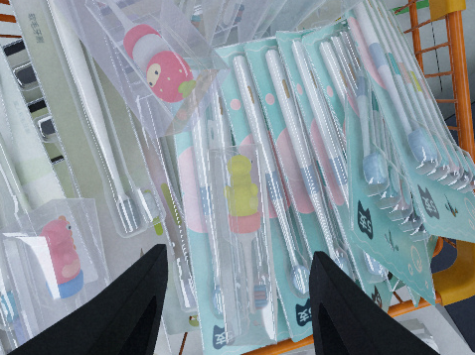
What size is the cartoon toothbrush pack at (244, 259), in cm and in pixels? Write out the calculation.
Physical size: about 12.1 cm
Opposite edges: (233, 145), (253, 344)
Size in pixels = sqrt((253 - 233)^2 + (344 - 145)^2) = 200 px
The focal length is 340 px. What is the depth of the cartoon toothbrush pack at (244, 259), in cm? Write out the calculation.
Distance = focal length * physical size / size in pixels = 340 * 12.1 / 200 = 20.6 cm
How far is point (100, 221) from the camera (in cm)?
25.6
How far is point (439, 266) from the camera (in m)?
0.804
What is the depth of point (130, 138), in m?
0.271
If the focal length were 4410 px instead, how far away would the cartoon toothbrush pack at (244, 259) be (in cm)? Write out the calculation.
Distance = focal length * physical size / size in pixels = 4410 * 12.1 / 200 = 266.8 cm
